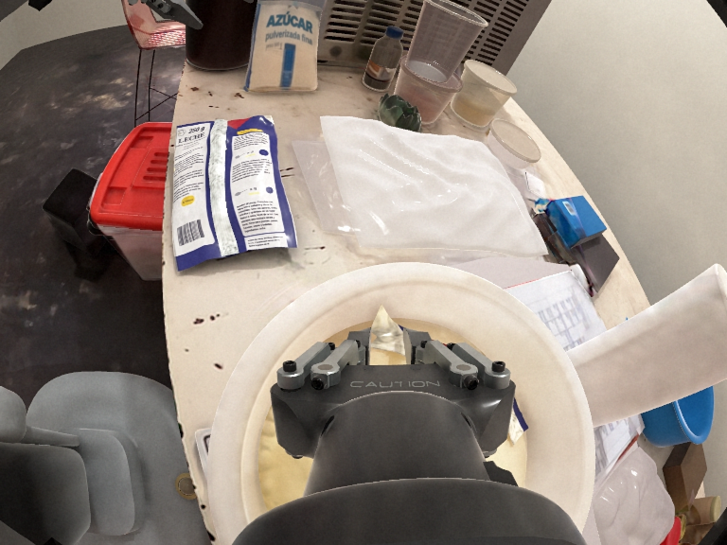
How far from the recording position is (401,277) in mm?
209

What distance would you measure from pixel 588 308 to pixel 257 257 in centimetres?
45.9

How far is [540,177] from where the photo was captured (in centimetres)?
58.4

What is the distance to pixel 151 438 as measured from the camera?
582mm

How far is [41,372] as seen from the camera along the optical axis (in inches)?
28.34

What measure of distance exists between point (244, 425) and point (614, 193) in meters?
0.996

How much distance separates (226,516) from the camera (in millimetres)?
115

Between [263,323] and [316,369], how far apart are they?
0.650 ft

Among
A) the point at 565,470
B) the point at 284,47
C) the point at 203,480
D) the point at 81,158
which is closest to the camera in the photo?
the point at 565,470

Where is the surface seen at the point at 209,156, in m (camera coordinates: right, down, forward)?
(-0.177, -0.133, 0.336)

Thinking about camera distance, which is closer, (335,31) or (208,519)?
(208,519)

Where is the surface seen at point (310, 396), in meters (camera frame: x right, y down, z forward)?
(-0.019, 0.044, 0.109)

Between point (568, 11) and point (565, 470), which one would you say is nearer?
point (565, 470)

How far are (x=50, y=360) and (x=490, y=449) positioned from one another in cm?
133.0

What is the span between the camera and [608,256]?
0.475 meters

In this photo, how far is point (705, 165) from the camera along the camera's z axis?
0.441m

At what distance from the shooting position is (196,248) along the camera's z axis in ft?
0.986

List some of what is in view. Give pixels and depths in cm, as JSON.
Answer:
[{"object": "clear plastic cup", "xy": [439, 27], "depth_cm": 37.8}, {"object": "white plastic bag", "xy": [435, 190], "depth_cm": 39.8}, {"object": "small bottle", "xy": [379, 77], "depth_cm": 53.6}]
